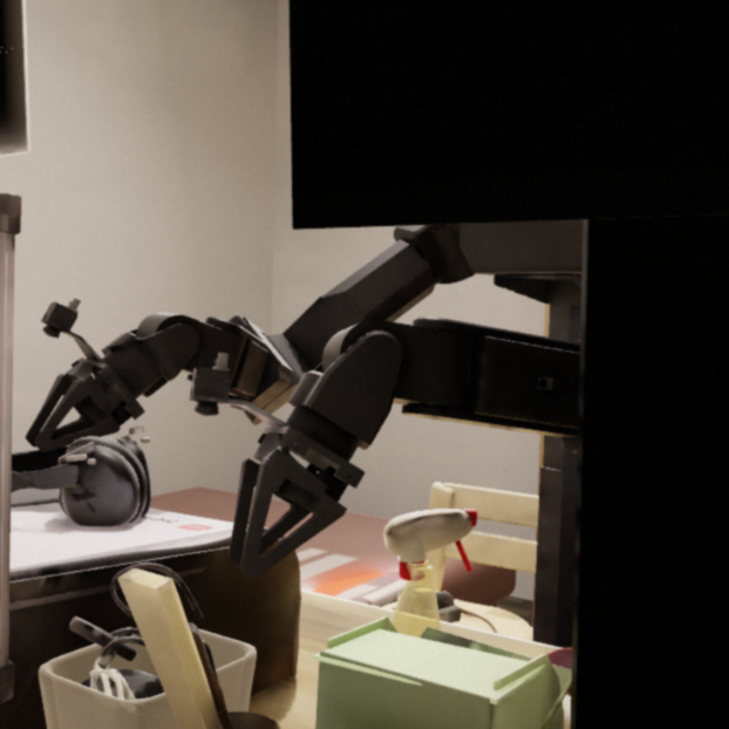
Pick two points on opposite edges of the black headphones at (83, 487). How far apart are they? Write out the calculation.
True span ≈ 8.2 cm
Edges: (73, 441), (92, 526)
Apparent span = √((92 - 73)² + (526 - 441)²) = 87 px
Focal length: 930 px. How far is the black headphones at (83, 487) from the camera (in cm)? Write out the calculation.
Depth = focal length · true span / apparent span = 930 · 8.2 / 87 = 87.7 cm
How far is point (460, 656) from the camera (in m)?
0.474
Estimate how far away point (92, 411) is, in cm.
97.1
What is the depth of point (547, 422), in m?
0.748
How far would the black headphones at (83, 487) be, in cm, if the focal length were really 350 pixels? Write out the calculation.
Depth = focal length · true span / apparent span = 350 · 8.2 / 87 = 33.0 cm
